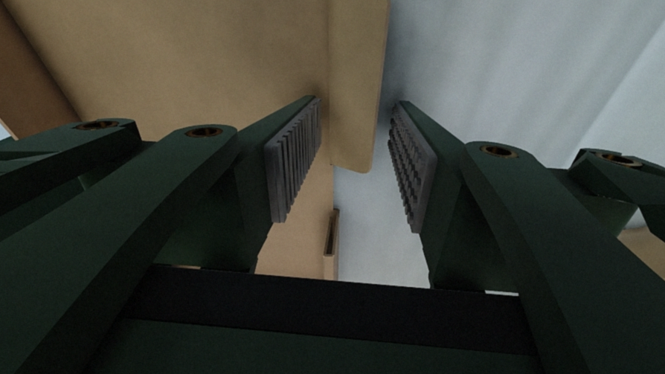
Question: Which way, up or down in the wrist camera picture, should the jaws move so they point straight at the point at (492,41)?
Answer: up

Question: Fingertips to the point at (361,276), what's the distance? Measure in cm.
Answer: 15.5 centimeters

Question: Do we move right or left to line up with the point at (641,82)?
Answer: right

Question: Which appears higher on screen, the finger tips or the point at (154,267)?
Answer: the finger tips

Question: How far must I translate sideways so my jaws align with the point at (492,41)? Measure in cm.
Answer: right: 5.8 centimeters

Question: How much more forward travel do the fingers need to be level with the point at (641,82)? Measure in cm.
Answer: 1.3 centimeters

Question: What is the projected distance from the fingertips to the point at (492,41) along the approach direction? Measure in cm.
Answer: 0.9 centimeters

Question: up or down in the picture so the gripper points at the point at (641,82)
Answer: up

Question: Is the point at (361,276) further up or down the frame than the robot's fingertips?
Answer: down

